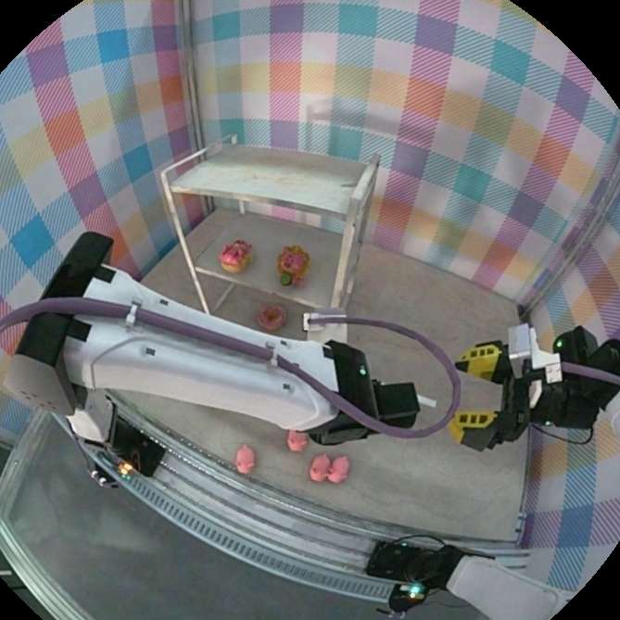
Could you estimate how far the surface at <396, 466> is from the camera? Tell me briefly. 41.9 centimetres, roughly.
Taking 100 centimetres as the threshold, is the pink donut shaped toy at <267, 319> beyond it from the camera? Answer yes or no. no
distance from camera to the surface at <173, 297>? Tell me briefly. Around 63.0 centimetres.
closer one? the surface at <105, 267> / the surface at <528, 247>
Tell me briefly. Looks like the surface at <105, 267>.
